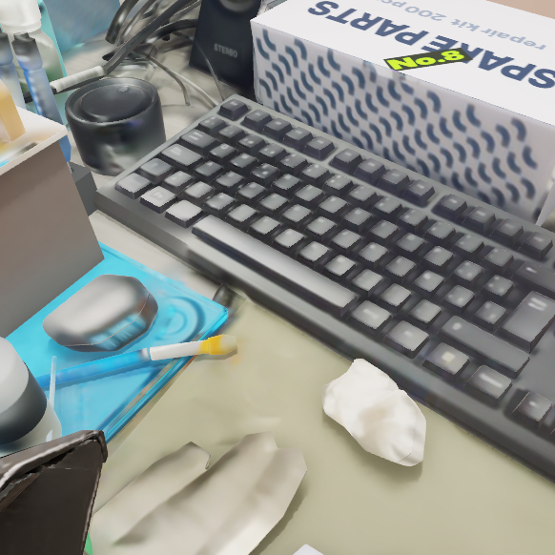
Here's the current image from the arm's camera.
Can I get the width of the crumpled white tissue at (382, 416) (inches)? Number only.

1.3

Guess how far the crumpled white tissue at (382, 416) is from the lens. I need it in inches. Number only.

10.8

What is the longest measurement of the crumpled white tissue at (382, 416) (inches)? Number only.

2.2

